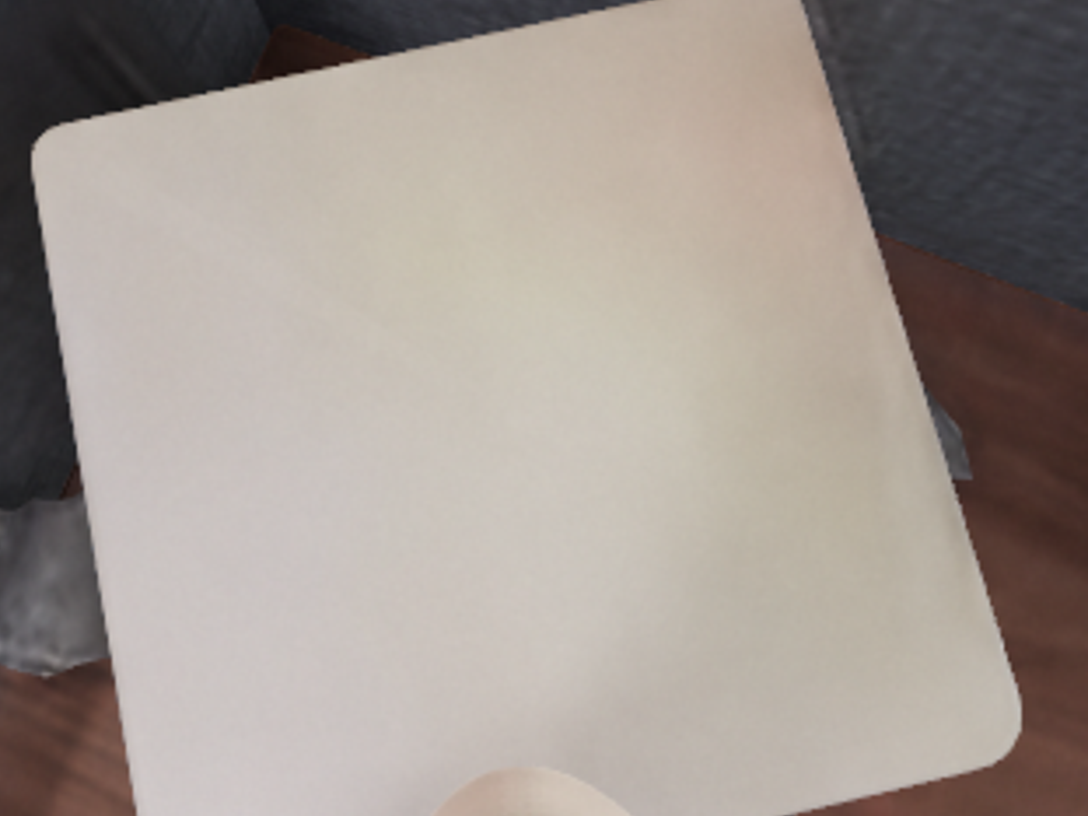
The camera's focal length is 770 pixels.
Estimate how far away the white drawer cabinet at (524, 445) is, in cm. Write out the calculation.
True size ≈ 14.5 cm
Edges: (94, 550), (909, 353)
Size in the image = √((909 - 94)² + (550 - 353)²) = 838 px
Depth = focal length × true size / size in the image = 770 × 14.5 / 838 = 13.3 cm
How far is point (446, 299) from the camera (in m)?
0.14
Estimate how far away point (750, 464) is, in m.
0.13
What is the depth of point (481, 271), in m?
0.14
